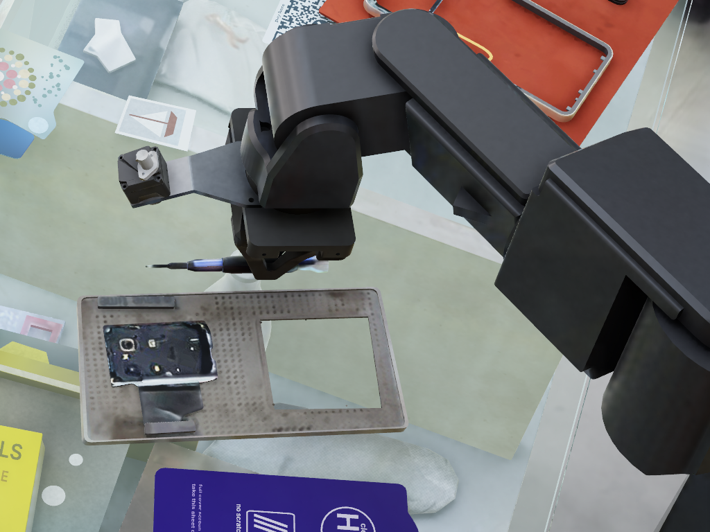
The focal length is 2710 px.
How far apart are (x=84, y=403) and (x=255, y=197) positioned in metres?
0.170

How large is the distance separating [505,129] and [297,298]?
0.935 ft

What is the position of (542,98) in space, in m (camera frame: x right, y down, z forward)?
(0.130, -0.116, 1.874)

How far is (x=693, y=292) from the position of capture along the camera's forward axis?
1.392 metres

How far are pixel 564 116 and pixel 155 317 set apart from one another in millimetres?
338

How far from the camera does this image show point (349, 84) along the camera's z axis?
1.534 metres

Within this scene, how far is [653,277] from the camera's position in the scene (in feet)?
4.606

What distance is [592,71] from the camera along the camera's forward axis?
1.896 m

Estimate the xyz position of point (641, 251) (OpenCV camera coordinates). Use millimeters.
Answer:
(149, -7, 1408)

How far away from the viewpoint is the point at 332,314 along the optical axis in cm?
173.2

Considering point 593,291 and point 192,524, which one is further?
point 192,524

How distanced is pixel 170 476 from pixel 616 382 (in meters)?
0.330

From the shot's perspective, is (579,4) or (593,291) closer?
(593,291)

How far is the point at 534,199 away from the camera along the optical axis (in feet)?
4.765

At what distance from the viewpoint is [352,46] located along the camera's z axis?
1548mm

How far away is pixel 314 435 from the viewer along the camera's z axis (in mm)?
1686

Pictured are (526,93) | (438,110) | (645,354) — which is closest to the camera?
(645,354)
